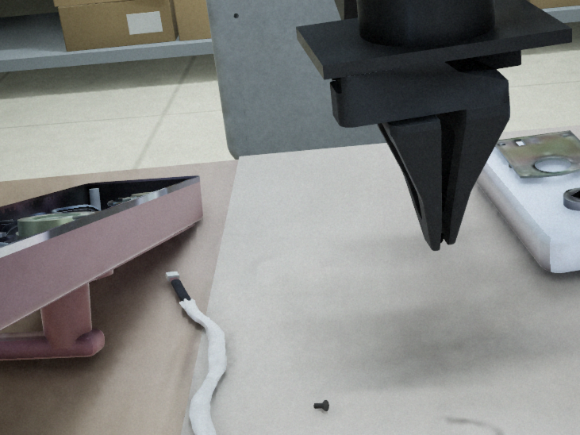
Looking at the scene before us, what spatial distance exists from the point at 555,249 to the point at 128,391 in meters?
0.233

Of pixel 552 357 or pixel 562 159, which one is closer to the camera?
pixel 552 357

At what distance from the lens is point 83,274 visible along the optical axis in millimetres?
492

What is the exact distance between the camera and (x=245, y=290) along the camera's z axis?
0.626 m

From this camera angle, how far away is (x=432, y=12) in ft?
1.454

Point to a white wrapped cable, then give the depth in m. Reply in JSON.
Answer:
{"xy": [216, 339], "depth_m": 0.571}

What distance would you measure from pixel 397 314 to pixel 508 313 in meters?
0.056

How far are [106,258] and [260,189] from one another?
24.0 centimetres

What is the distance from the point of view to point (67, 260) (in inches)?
18.64

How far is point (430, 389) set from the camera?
1.700ft

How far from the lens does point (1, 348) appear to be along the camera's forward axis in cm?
57.2

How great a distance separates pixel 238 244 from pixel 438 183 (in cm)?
22.6

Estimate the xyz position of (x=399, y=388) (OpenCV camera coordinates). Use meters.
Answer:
(0.051, 0.079, 0.522)

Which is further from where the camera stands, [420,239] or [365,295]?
[420,239]

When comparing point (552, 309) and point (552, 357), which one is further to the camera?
point (552, 309)

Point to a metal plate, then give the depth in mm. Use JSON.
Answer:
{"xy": [558, 141], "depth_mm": 691}

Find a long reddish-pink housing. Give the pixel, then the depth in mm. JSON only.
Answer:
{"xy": [24, 279], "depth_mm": 426}

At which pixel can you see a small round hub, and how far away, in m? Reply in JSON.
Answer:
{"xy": [579, 202], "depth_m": 0.611}

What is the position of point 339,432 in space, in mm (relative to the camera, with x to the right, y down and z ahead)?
(22, 95, 496)

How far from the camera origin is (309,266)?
64.4 cm

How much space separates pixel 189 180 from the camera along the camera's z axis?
694mm
